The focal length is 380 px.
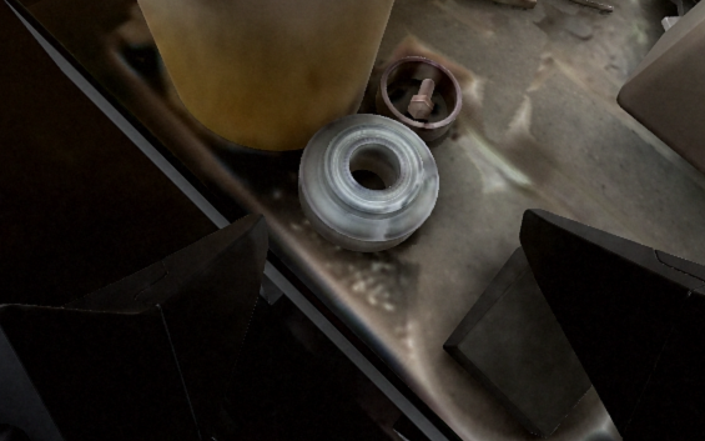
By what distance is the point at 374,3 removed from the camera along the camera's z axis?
0.10 meters

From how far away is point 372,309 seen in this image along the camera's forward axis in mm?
133

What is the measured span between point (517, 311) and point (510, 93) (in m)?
0.11

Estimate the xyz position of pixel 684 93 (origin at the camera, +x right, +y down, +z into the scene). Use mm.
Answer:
(86, -33, 94)

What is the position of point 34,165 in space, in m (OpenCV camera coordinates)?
(-0.269, -0.047, 0.335)

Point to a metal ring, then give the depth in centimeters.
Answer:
(418, 66), 16.1 centimeters

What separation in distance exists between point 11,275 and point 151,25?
453mm

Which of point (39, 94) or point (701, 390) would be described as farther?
point (39, 94)

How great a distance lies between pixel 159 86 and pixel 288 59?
77mm

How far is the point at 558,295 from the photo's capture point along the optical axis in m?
0.09

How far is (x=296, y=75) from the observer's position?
0.11 metres

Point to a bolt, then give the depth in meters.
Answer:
[417, 109], 0.156 meters

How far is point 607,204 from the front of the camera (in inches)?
6.36

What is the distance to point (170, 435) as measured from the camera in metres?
0.07

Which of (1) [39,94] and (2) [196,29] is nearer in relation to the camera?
(2) [196,29]

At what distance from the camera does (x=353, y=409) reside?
2.927 ft

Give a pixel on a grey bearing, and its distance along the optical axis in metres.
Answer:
(356, 140), 0.129 metres

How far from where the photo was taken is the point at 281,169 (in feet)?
0.48

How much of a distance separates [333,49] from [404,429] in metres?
0.87

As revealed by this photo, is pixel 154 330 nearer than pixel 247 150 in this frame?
Yes
